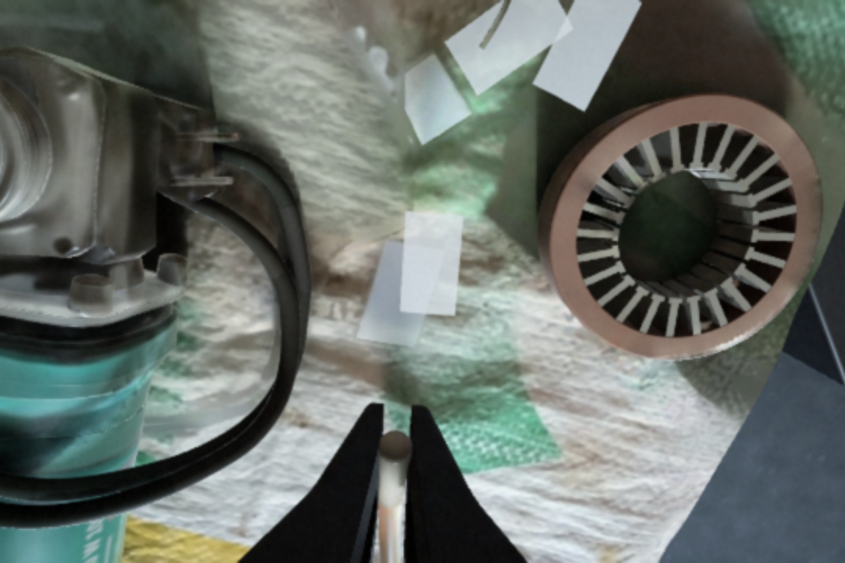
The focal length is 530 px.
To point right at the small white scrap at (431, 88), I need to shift 0.3 in to the right and 1.8 in up.
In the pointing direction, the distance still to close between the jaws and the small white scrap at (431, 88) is 4.8 in.
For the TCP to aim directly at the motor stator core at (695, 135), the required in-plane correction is 3.7 in to the right and 1.4 in up.
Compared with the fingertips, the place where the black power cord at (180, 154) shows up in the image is higher.
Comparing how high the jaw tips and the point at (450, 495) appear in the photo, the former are higher.
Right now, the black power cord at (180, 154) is 5.2 in from the gripper tips.
